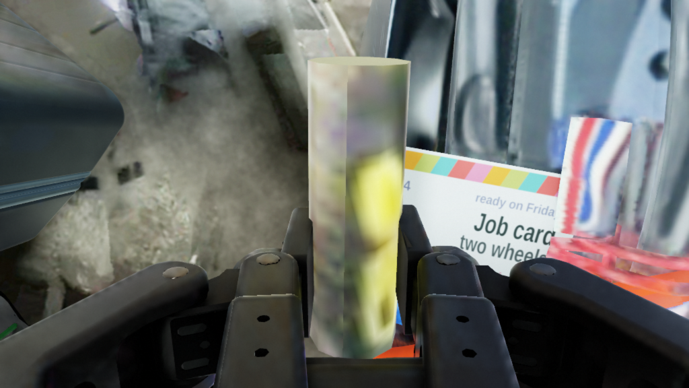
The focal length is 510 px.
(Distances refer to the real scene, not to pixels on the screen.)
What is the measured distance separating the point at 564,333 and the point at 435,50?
0.184 metres

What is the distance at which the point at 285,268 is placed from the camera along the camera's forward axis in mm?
106

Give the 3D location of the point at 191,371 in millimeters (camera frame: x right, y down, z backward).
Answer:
(-31, 36, -105)

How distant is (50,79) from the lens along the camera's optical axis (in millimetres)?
616

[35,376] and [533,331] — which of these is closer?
[35,376]

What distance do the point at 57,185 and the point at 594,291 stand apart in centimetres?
78.7

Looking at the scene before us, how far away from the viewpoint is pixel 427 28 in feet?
0.842

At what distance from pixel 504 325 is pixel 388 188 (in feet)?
0.144

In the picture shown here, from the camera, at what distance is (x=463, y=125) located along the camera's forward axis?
8.52 inches

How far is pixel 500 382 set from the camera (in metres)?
0.066

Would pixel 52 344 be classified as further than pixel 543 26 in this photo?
No

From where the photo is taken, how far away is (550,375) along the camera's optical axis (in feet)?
0.348

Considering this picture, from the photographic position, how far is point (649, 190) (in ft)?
0.702

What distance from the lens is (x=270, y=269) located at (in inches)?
4.18

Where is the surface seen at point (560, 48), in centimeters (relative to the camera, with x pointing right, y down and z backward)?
(8.6, -5.8, -20.6)

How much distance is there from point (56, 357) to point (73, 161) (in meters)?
0.729

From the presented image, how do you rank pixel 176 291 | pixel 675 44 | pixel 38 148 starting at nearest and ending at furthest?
1. pixel 176 291
2. pixel 675 44
3. pixel 38 148
